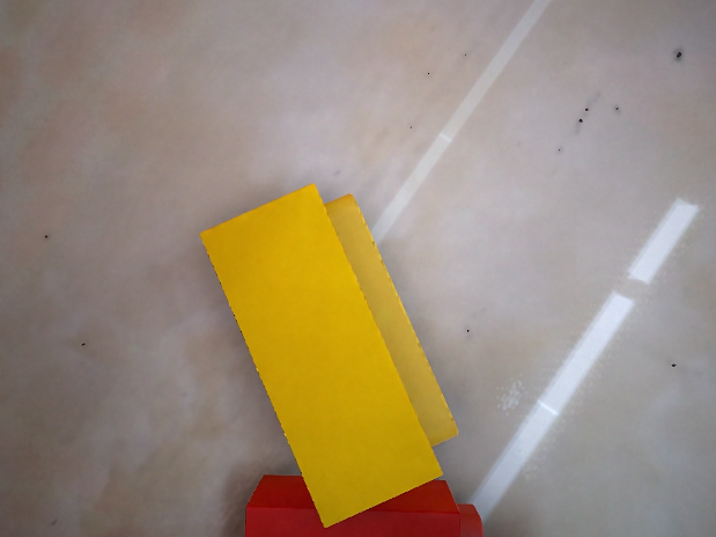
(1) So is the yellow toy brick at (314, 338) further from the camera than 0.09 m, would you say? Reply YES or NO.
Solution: NO
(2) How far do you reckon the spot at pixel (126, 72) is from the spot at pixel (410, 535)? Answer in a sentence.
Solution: The 3D distance between the spot at pixel (126, 72) and the spot at pixel (410, 535) comes to 0.112 m.
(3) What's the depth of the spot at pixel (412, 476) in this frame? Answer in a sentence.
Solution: The distance between the lens and the spot at pixel (412, 476) is 0.073 m.
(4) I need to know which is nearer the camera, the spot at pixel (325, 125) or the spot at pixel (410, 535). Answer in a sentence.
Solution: In the depth comparison of the spot at pixel (325, 125) and the spot at pixel (410, 535), the closer one is the spot at pixel (410, 535).
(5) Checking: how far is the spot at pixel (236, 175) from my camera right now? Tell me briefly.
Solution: The spot at pixel (236, 175) sits 0.108 m from the camera.
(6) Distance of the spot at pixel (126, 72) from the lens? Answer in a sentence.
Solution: The range from the camera to the spot at pixel (126, 72) is 0.110 m.
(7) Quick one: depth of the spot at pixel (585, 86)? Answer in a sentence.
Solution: By my estimate, the spot at pixel (585, 86) is 0.108 m from the camera.
